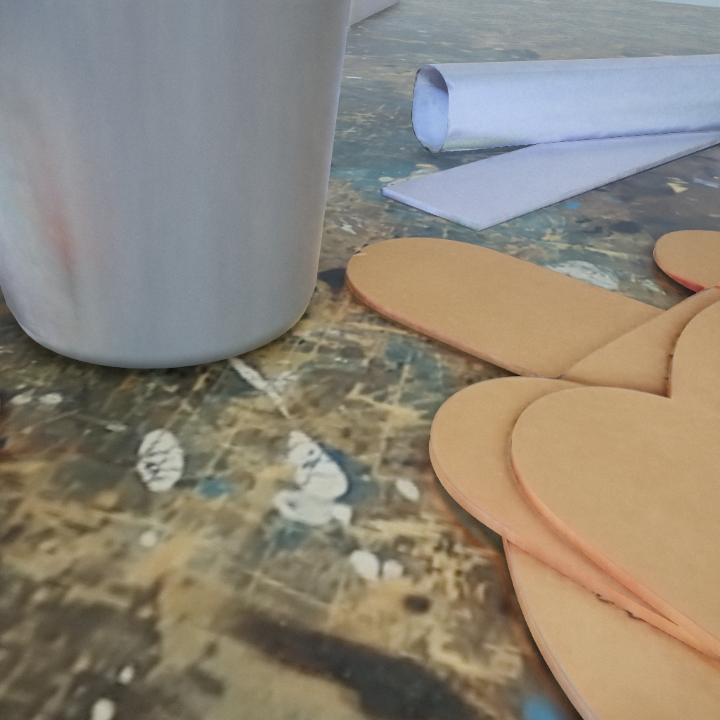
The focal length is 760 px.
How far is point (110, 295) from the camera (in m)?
0.192
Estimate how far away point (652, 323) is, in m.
0.232
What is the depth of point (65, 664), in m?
0.134
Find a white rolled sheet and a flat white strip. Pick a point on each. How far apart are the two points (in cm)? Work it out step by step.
White rolled sheet: pixel (564, 88), depth: about 38.5 cm
Flat white strip: pixel (537, 178), depth: about 35.9 cm
Offset across the image: about 5.6 cm
Depth offset = 38.5 - 35.9 = 2.6 cm
Distance = sqrt(offset across the image^2 + depth offset^2) = sqrt(5.6^2 + 2.6^2) = 6.2 cm
